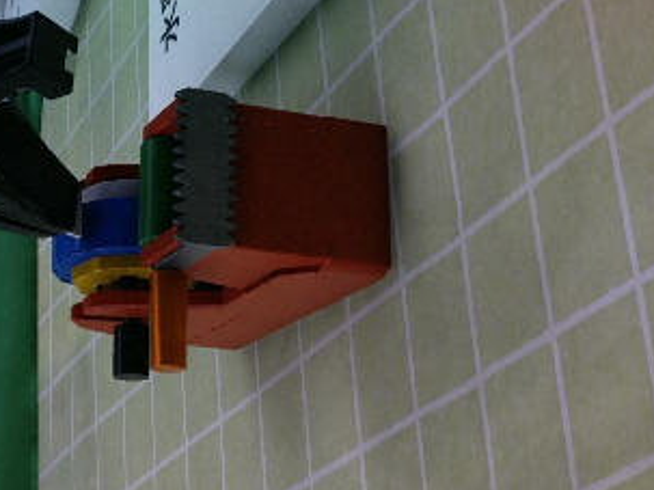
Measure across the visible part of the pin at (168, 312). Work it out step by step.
Actual size ~ 3.7 cm
Endpoints: (168, 265), (168, 372)
Size in the image = 372 - 265 = 107 px
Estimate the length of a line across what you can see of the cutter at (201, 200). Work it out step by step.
Actual size ~ 5.9 cm
Endpoints: (193, 263), (216, 91)
Size in the image = sqrt((216 - 193)**2 + (263 - 91)**2) = 174 px
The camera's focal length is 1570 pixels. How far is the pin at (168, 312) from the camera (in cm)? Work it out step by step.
Distance = focal length * actual size / size in the image = 1570 * 3.7 / 107 = 54.3 cm
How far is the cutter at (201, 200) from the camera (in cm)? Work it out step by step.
Distance = focal length * actual size / size in the image = 1570 * 5.9 / 174 = 53.2 cm
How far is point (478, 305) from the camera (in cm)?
49.2
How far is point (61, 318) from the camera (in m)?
0.905
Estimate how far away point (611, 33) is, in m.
0.443
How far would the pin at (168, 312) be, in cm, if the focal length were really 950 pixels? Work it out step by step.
Distance = focal length * actual size / size in the image = 950 * 3.7 / 107 = 32.9 cm
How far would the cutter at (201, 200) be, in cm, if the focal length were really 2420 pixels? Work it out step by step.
Distance = focal length * actual size / size in the image = 2420 * 5.9 / 174 = 82.1 cm
